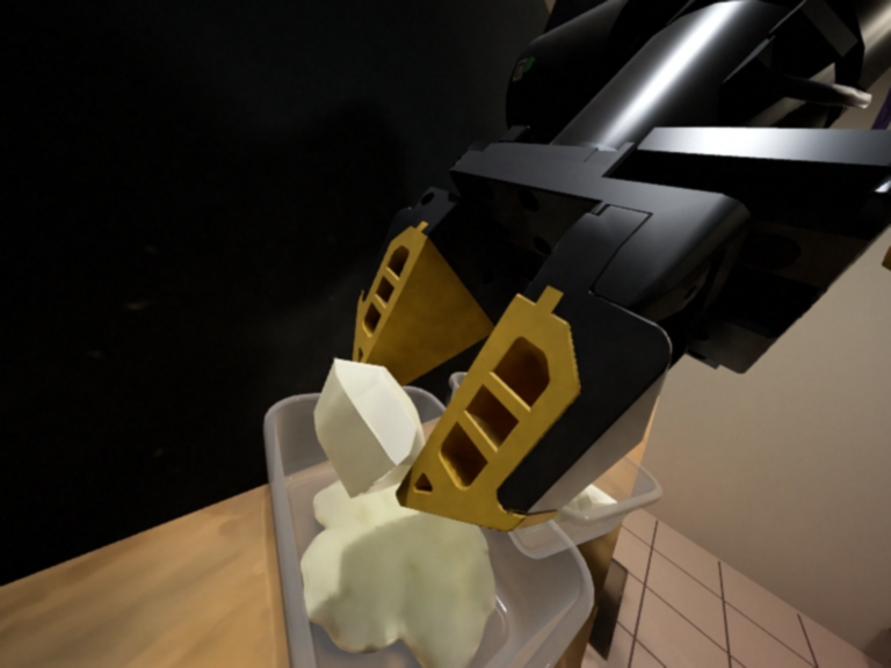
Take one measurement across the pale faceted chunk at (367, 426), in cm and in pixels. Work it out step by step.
Actual size: about 4.1 cm
Endpoints: (334, 359), (397, 484)
Size in pixels = sqrt((397 - 334)^2 + (484 - 359)^2) = 140 px
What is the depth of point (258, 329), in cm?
15.8
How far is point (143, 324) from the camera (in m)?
0.124
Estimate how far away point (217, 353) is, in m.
0.148
